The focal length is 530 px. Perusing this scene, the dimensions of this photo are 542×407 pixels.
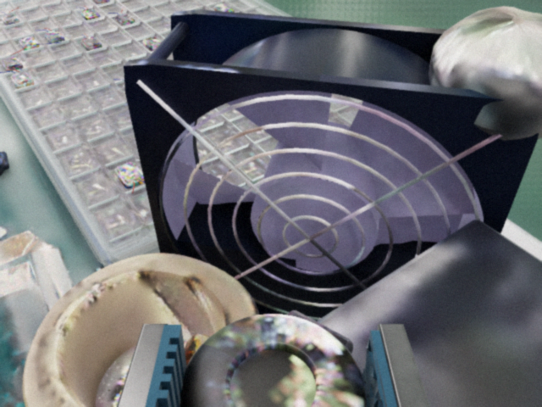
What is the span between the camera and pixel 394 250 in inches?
10.14

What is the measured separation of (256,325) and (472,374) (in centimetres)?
6.9

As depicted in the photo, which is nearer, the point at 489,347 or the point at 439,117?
the point at 489,347

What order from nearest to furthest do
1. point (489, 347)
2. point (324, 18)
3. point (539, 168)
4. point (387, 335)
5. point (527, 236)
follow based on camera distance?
point (387, 335)
point (489, 347)
point (527, 236)
point (539, 168)
point (324, 18)

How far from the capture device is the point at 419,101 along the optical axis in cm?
18.0

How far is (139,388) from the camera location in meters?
0.11

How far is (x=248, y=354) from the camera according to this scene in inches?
5.06

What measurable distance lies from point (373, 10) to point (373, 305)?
57.9 cm

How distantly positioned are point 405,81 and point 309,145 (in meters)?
0.05

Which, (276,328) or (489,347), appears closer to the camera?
(276,328)

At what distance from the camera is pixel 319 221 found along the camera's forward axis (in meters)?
0.23

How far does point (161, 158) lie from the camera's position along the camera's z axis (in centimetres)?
22.4

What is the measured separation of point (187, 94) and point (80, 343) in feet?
0.39

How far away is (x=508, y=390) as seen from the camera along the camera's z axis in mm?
150

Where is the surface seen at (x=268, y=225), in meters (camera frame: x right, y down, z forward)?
(-0.001, 0.010, 0.243)

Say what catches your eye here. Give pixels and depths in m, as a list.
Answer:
- small electronic component [8, 63]: 0.478 m

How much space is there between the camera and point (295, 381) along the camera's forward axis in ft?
0.41

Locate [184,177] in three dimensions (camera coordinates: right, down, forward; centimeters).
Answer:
(-4.2, -1.3, 25.5)
